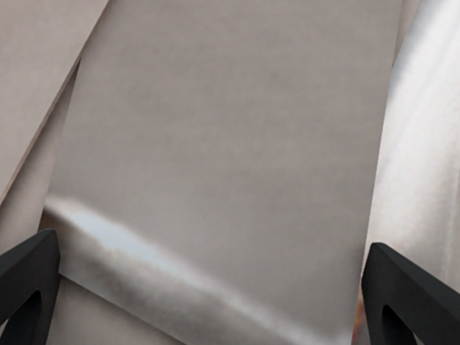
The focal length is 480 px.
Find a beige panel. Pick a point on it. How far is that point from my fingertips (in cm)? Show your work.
Where the fingertips would meet: pixel (212, 254), depth ≈ 11.9 cm
Beige panel: pixel (245, 46), depth ≈ 14.1 cm
Ahead = object depth - fingertip depth = 14.1 - 11.9 = 2.2 cm
Right of the fingertips ≈ 1.0 cm
Down from the fingertips ≈ -5.7 cm
Distance = √(ahead² + right² + down²) = √(2.2² + 1.0² + (-5.7)²) = 6.2 cm
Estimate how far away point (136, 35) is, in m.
0.144
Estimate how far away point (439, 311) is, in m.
0.082
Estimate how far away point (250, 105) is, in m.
0.134
